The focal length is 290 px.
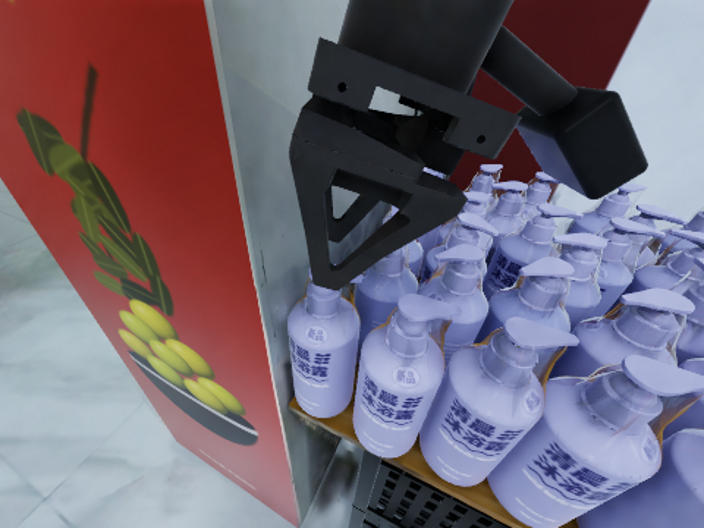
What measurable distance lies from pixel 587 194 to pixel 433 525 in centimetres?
56.7

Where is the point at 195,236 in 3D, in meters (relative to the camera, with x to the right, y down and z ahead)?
(-0.146, -0.025, 0.256)

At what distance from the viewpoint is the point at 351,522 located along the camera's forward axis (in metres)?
0.637

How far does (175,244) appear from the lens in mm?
277

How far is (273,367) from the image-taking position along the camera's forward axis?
33.3cm

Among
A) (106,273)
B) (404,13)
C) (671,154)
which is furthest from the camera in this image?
(671,154)

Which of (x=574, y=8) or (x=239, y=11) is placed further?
(x=574, y=8)

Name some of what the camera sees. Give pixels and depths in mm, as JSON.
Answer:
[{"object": "purple pump bottle", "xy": [487, 424], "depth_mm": 259}]

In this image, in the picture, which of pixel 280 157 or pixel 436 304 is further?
pixel 436 304

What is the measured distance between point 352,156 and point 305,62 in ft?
0.590

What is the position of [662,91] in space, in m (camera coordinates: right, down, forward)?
(0.596, -0.338, 0.637)

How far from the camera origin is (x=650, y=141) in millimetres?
683

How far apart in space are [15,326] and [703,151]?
2308 millimetres

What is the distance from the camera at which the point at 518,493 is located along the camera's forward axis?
11.94 inches

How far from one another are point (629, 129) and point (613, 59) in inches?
29.07

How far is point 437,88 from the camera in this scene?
0.086 metres

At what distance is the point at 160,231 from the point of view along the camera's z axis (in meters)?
0.275

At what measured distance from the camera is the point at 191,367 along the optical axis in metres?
0.450
